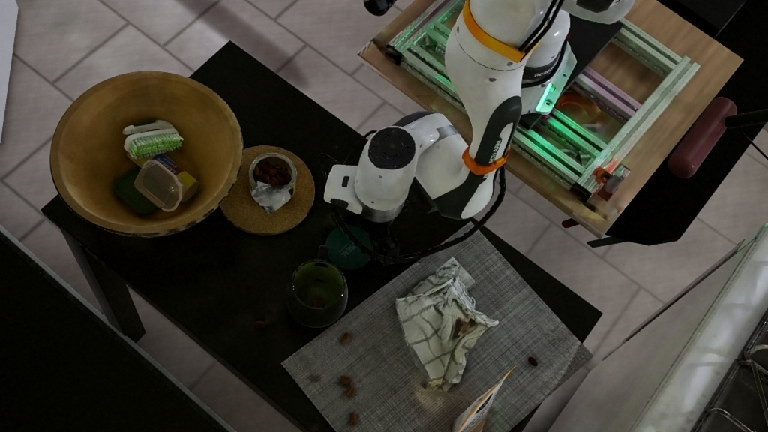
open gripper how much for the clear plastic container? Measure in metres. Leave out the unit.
0.06
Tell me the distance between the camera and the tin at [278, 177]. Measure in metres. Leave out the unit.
1.59
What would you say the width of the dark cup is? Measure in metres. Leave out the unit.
0.11
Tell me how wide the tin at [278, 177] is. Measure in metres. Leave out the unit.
0.08
